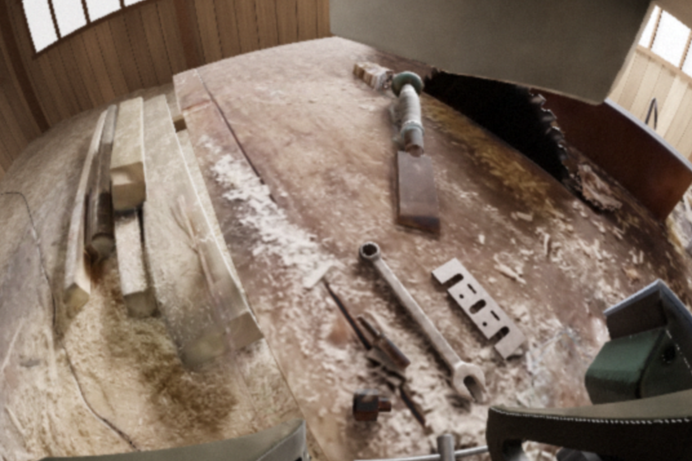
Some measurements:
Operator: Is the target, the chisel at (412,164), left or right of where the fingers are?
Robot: From what I can see, right.
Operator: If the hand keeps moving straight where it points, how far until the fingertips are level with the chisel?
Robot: 189 millimetres.
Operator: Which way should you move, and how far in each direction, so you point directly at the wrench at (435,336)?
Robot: Correction is 39 millimetres right and 7 millimetres up.
